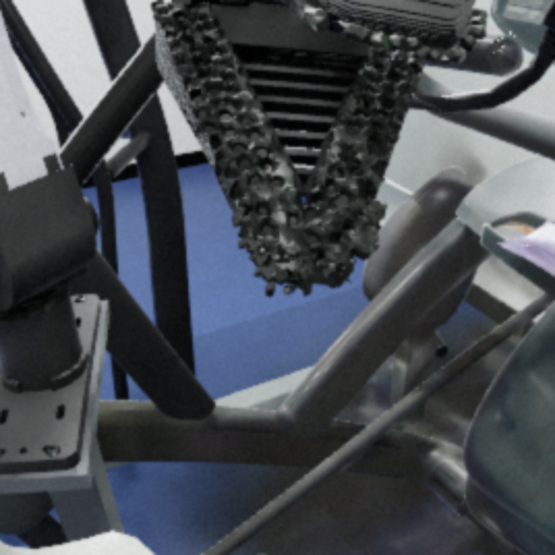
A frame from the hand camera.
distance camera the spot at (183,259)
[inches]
I'd say 68 inches.
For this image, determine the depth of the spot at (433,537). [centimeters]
The depth is 152 centimeters.
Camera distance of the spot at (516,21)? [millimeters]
622 millimeters.
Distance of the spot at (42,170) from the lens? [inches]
It's about 14 inches away.
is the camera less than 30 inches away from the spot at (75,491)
yes
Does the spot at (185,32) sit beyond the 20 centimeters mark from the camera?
no
